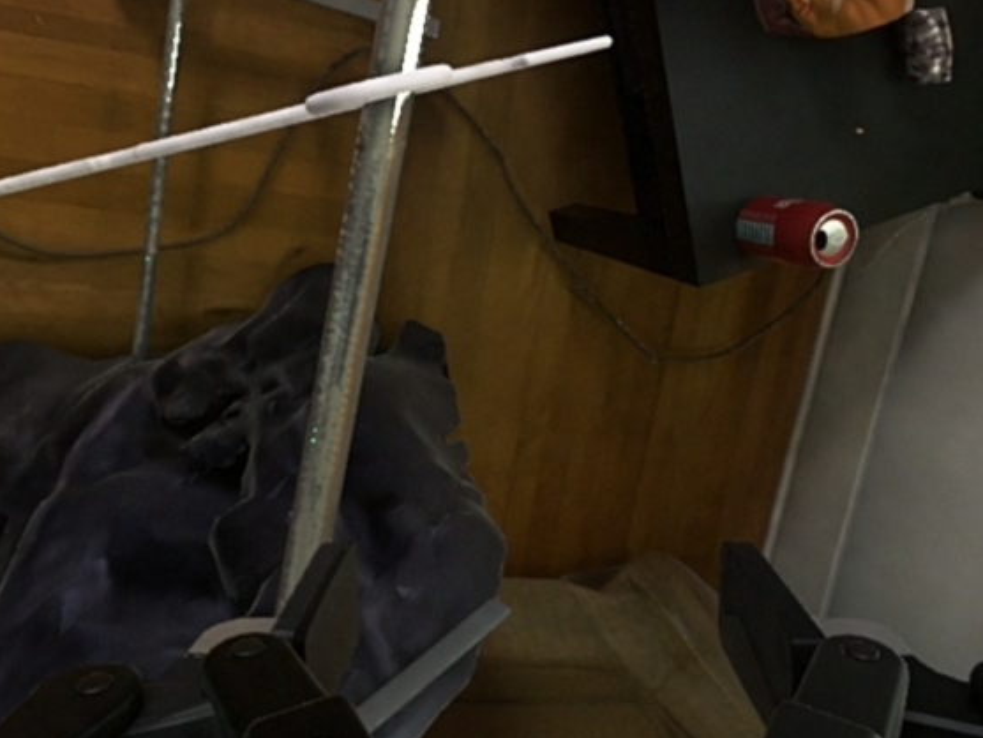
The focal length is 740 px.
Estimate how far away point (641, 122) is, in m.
1.005
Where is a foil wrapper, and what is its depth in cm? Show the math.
Pixel: (918, 57)
Opposite edges: (923, 8), (926, 84)
Apparent span = √((926 − 923)² + (84 − 8)²) = 76 px
Real span ≈ 7.7 cm
Distance from the camera = focal length × real span ÷ apparent span = 740 × 7.7 ÷ 76 = 75.0 cm
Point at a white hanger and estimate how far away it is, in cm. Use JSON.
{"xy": [382, 89], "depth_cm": 25.0}
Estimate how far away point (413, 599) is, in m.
0.551
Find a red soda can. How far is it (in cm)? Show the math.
Pixel: (793, 233)
Opposite edges: (736, 226), (855, 239)
Apparent span = √((855 − 736)² + (239 − 226)²) = 120 px
Real span ≈ 12.2 cm
Distance from the camera = focal length × real span ÷ apparent span = 740 × 12.2 ÷ 120 = 75.2 cm
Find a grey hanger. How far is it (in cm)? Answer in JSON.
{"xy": [373, 708], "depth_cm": 48.0}
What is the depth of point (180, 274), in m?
1.057
